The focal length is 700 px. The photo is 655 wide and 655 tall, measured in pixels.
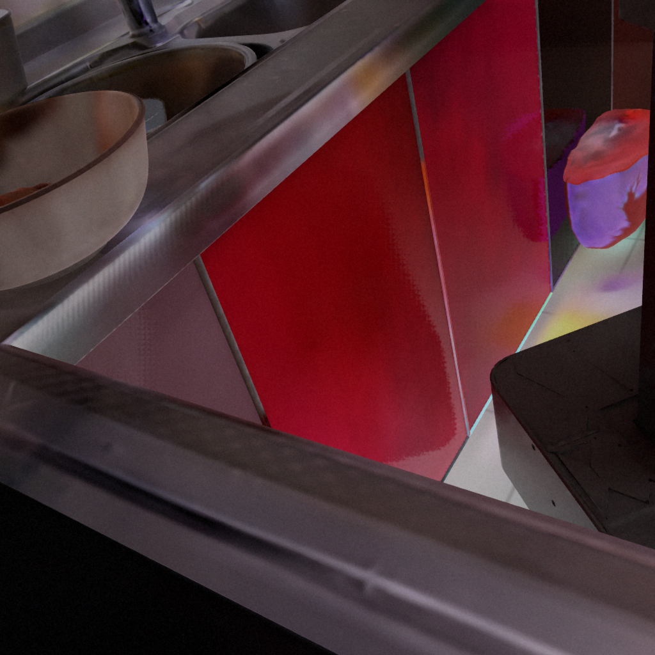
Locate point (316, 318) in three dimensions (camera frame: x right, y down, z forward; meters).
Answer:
(-0.011, -0.009, 0.712)

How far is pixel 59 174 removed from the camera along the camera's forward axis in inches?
21.06

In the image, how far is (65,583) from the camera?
0.251 metres

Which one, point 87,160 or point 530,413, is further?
point 530,413

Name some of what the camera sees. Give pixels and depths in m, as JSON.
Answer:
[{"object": "tap", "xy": [134, 9], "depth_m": 0.935}]

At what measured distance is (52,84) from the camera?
894 mm

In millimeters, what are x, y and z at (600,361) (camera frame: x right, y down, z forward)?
(385, 48, 986)

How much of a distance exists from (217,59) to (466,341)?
0.524m

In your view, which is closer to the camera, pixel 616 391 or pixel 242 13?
pixel 616 391

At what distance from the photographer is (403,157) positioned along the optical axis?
0.796 metres

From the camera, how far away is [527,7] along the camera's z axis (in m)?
1.009

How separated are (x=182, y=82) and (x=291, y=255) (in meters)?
0.387

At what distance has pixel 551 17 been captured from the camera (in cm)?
109.3

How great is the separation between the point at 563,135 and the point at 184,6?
676mm

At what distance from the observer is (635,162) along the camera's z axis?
1.204 meters

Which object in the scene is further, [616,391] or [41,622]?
[616,391]

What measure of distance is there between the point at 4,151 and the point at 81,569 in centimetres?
38.3

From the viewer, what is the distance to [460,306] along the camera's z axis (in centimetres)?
100.5
